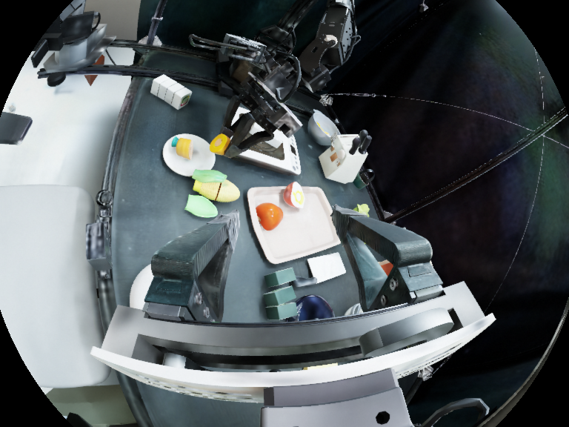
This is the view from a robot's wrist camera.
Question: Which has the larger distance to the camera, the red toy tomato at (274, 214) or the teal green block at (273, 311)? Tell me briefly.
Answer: The red toy tomato lies farther out.

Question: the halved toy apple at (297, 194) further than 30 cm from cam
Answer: Yes

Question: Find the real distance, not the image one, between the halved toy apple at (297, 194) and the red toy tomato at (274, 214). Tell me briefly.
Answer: The distance is about 8.4 cm.

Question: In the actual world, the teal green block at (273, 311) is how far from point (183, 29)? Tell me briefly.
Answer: 75.2 cm

